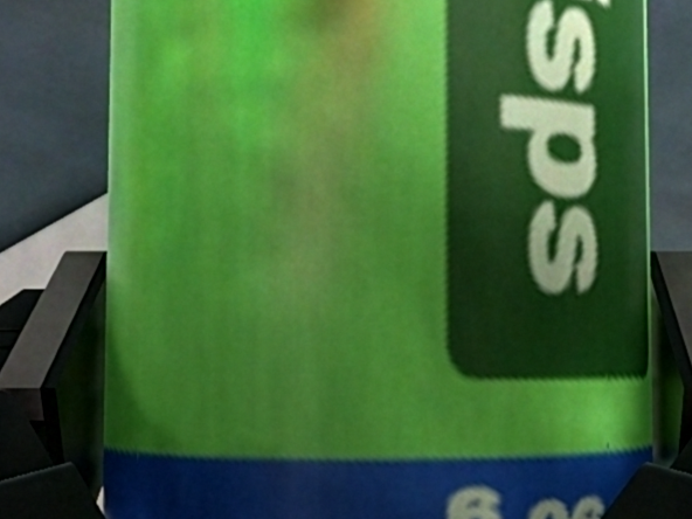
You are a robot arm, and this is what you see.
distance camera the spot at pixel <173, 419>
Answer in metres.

Approximately 0.158 metres.

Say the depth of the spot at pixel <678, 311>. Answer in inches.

Close to 6.6 inches.

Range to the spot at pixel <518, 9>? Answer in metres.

0.155 metres or so.

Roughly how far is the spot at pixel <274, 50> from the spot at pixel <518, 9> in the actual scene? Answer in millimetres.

Straight line: 26 millimetres.

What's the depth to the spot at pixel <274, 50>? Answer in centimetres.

Its depth is about 15.4 centimetres.

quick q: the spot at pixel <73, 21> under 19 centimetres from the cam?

nope

